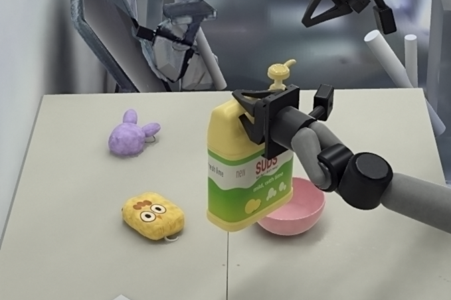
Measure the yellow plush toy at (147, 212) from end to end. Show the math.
Physical span ≈ 10.7 cm
Endpoints: (127, 200), (178, 231)
Apparent span = √((178 - 127)² + (231 - 200)²) = 60 px
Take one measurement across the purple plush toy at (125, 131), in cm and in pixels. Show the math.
Physical span ≈ 6.4 cm
Endpoints: (115, 126), (144, 143)
Apparent span = √((144 - 115)² + (143 - 126)²) = 34 px
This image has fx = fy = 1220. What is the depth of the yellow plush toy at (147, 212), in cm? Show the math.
Distance = focal length × physical span / apparent span = 1220 × 10.7 / 60 = 217.6 cm
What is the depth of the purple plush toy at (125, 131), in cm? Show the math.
Distance = focal length × physical span / apparent span = 1220 × 6.4 / 34 = 229.6 cm
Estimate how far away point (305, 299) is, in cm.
196.2
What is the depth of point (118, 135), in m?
2.320
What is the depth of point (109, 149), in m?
2.358
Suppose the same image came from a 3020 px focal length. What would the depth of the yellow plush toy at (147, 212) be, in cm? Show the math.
Distance = focal length × physical span / apparent span = 3020 × 10.7 / 60 = 538.6 cm
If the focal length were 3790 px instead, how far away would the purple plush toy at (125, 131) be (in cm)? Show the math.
Distance = focal length × physical span / apparent span = 3790 × 6.4 / 34 = 713.4 cm
